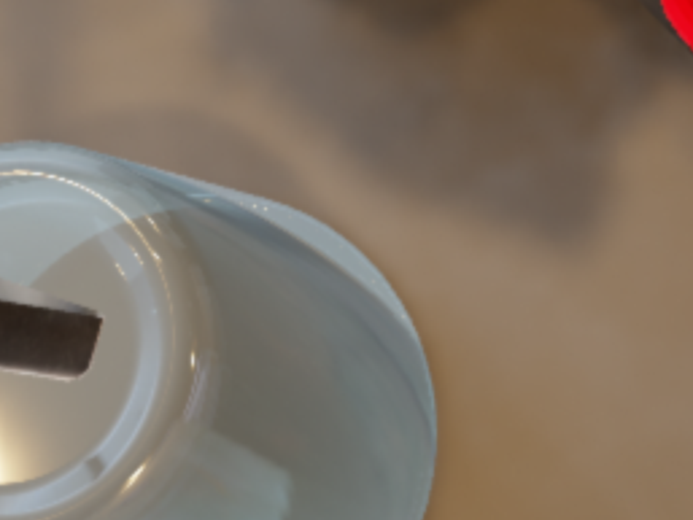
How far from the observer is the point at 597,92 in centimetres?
100.8

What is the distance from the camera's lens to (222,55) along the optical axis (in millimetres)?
1027

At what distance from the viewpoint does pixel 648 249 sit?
100.0cm

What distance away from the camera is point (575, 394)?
39.35 inches

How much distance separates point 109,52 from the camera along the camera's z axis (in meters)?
1.033

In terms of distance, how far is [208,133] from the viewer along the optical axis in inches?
40.37

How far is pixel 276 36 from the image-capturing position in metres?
1.025

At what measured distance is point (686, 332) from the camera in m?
0.996

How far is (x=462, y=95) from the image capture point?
3.327ft

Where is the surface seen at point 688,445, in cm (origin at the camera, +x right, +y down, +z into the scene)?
(4.9, 2.7, 99.3)
